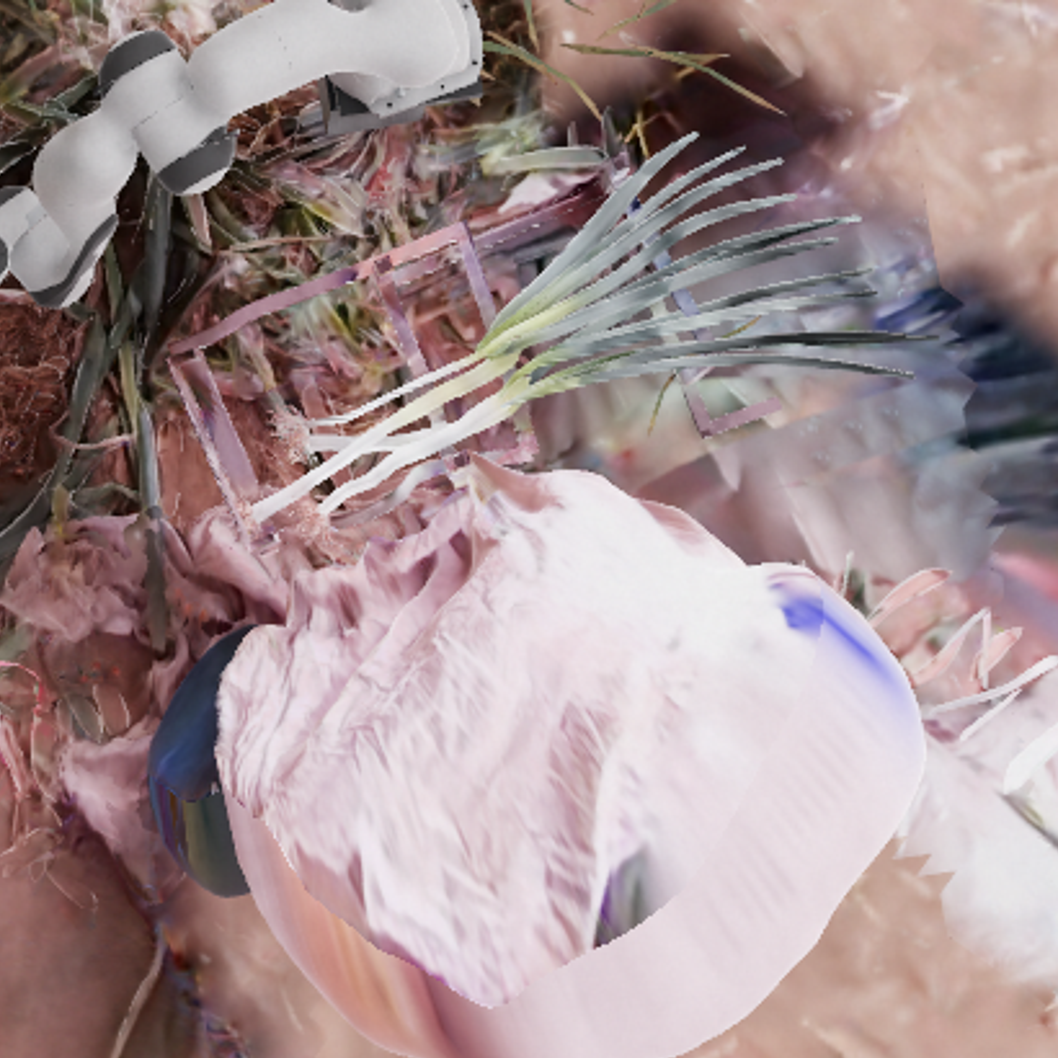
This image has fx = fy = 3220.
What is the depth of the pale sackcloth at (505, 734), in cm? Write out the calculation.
Actual span ≈ 85.2 cm
Edges: (312, 572), (788, 972)
Apparent span = √((788 − 312)² + (972 − 572)²) = 622 px
Depth = focal length × actual span / apparent span = 3220 × 85.2 / 622 = 441.1 cm
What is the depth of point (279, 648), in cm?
449.6
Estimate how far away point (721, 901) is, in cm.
419.9
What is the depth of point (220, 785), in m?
4.416
